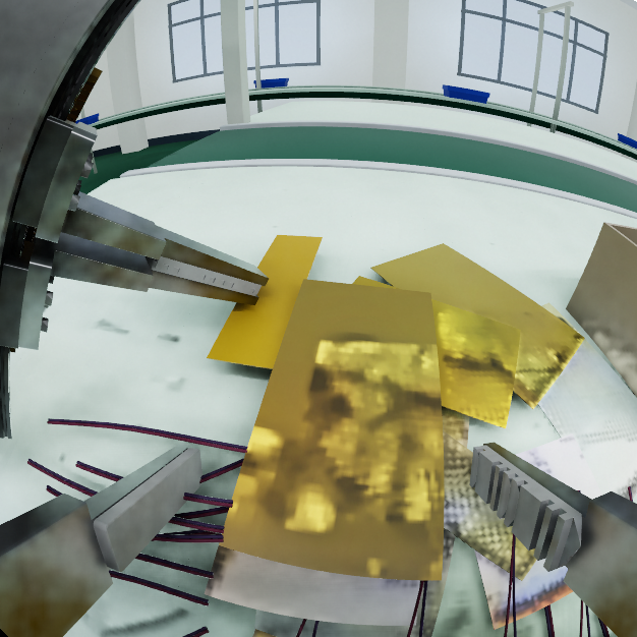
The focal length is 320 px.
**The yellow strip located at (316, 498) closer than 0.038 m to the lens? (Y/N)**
N

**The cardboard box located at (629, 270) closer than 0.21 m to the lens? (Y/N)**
Y

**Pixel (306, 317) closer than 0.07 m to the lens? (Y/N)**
N

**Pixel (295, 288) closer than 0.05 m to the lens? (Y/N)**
N

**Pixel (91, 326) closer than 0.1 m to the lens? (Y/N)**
N

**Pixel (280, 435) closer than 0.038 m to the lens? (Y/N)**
N

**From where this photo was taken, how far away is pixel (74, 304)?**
0.15 m

